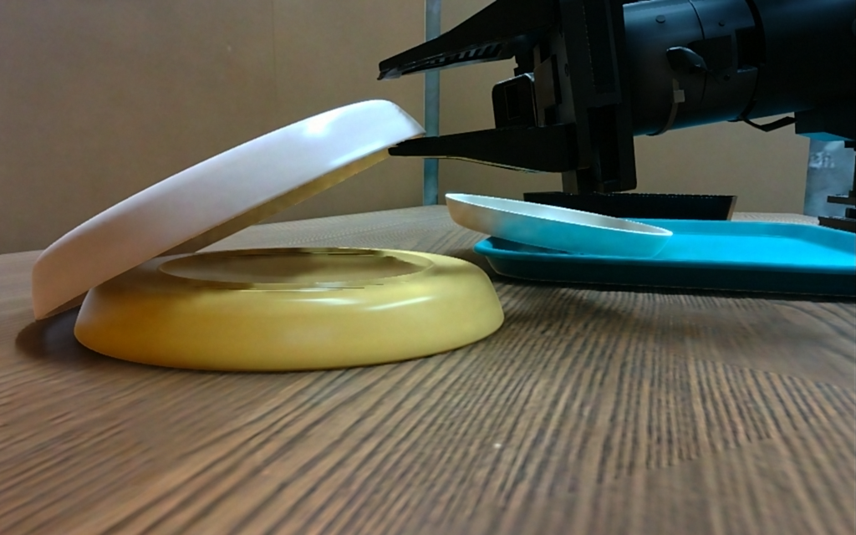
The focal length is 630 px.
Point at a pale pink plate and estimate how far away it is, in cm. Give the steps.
Pixel: (331, 152)
Opposite edges: (31, 286), (402, 110)
Size in the image = √((402 − 31)² + (286 − 110)²) = 411 px
Real size ≈ 15.0 cm
Depth = focal length × real size / size in the image = 630 × 15.0 / 411 = 23.0 cm
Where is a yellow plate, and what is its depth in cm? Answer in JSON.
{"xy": [231, 299], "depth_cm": 20.6}
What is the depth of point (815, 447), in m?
0.147
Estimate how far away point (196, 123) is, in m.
0.708
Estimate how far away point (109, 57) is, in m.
0.594
